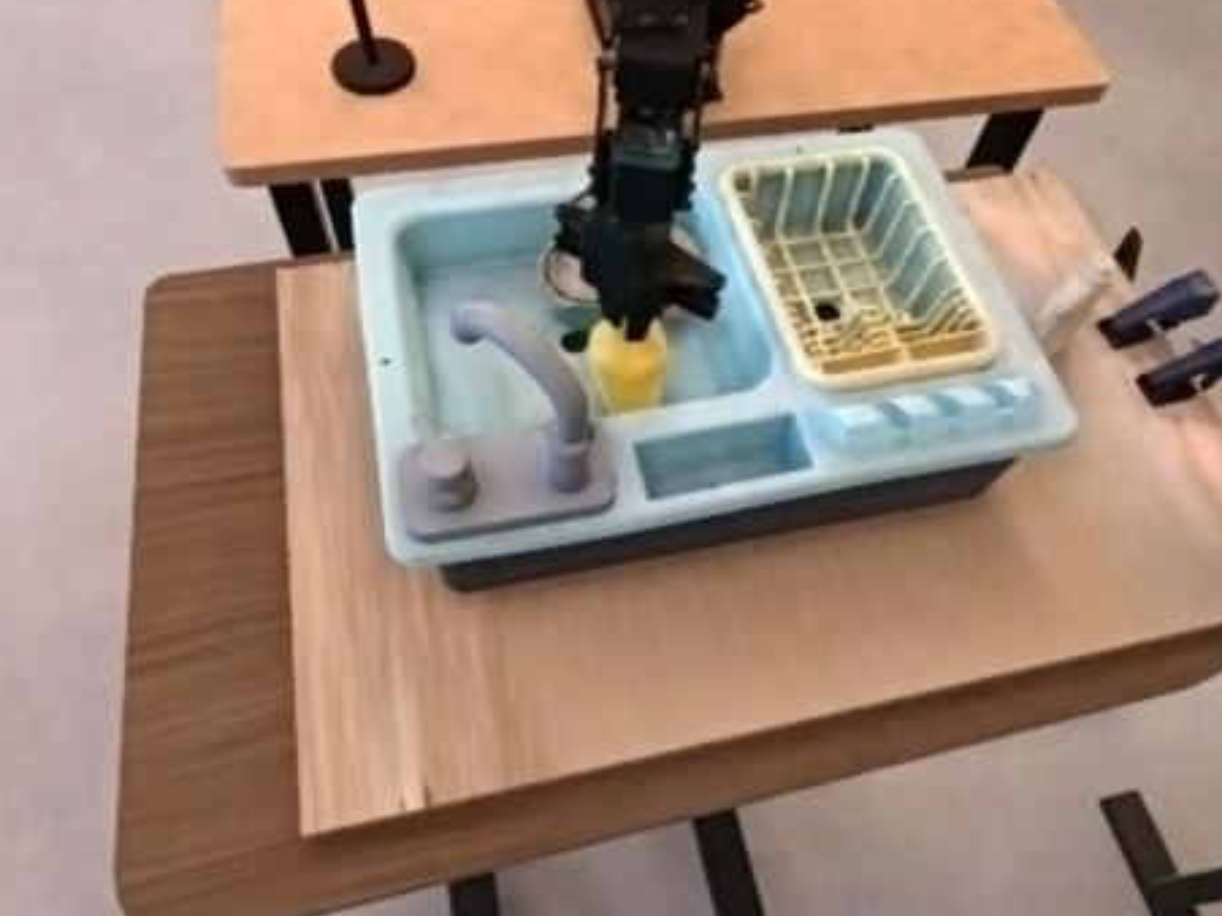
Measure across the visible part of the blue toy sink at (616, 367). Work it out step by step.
Physical size ≈ 39.0 cm
Opposite edges: (371, 397), (1023, 319)
Size in pixels = √((1023 - 371)² + (397 - 319)²) = 657 px
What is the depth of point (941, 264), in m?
0.58
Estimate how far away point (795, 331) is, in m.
0.54
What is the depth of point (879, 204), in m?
0.63
